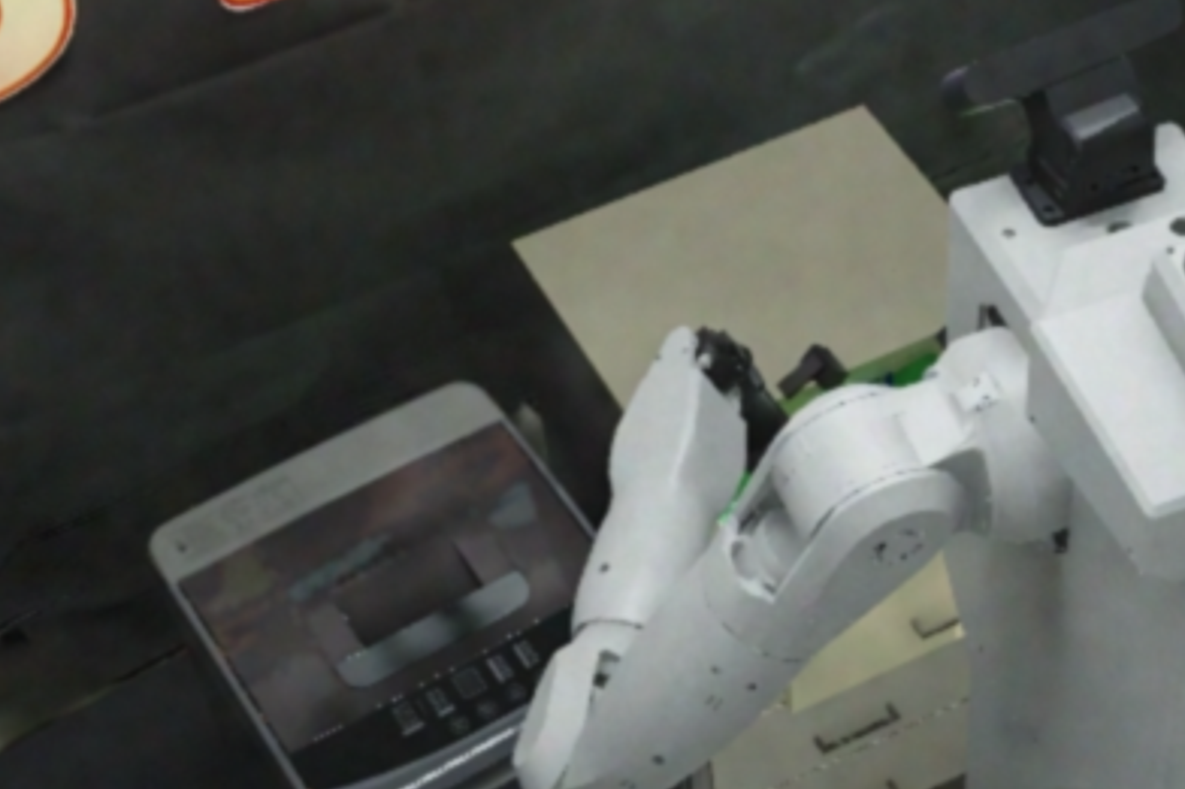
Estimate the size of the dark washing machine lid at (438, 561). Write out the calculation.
Physical span ≈ 41.1 cm
Opposite edges: (232, 669), (558, 500)
Span in pixels = √((558 - 232)² + (669 - 500)²) = 367 px
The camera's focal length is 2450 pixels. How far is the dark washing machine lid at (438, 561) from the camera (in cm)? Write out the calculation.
Distance = focal length · physical span / span in pixels = 2450 · 41.1 / 367 = 274.4 cm
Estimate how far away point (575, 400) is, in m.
2.717
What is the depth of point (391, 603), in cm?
271.4
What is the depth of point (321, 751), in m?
2.608
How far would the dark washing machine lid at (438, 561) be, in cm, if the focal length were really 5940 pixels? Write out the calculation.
Distance = focal length · physical span / span in pixels = 5940 · 41.1 / 367 = 665.2 cm
